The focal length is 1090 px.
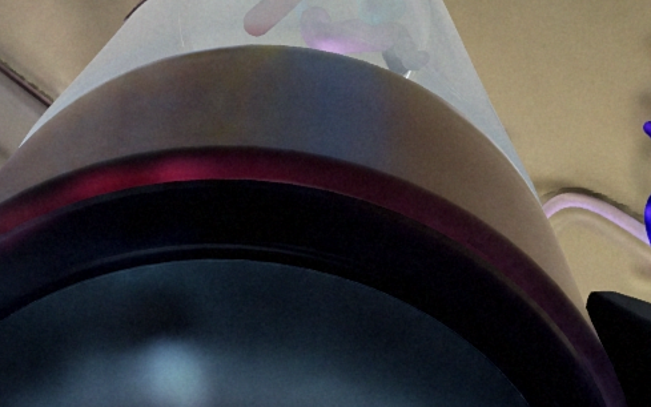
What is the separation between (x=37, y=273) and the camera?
0.257 ft

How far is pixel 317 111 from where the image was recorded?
0.09 meters

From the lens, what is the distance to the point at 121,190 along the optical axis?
8.0cm

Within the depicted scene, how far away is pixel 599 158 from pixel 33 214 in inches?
16.62

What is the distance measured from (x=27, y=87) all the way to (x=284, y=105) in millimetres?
633

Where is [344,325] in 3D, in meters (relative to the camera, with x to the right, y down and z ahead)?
(0.001, 0.009, 0.080)

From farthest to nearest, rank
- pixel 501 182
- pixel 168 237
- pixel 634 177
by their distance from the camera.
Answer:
pixel 634 177, pixel 501 182, pixel 168 237

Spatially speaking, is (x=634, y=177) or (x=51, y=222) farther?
(x=634, y=177)

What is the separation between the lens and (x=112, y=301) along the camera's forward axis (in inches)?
3.12

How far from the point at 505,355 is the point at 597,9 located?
0.37 metres

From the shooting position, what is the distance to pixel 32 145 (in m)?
0.10

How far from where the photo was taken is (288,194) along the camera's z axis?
7.9 cm

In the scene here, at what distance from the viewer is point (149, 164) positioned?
0.265 ft

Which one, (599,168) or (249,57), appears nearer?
(249,57)

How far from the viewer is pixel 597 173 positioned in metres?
0.48

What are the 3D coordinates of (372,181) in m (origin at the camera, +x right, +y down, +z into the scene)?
(0.003, -0.002, 0.081)

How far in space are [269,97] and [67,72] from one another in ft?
1.96

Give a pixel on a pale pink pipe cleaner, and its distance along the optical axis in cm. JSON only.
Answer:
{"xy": [575, 200], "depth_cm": 48.6}
